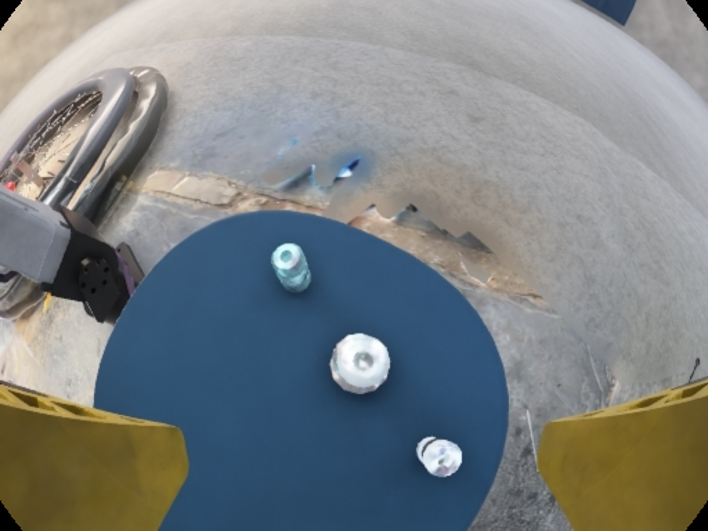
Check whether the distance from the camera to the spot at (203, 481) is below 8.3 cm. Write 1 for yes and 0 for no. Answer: 0
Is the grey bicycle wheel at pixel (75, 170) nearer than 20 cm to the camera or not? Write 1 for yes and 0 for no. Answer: 0
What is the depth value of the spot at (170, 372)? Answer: Estimated at 13.2 cm.
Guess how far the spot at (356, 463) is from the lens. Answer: Somewhere near 11.6 cm.
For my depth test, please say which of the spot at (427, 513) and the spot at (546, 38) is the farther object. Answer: The spot at (546, 38).
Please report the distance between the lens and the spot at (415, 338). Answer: That's 14.1 cm.
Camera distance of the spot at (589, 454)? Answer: Estimated at 3.9 cm.
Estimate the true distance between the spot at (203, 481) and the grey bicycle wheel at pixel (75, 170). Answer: The distance is about 47.6 cm.
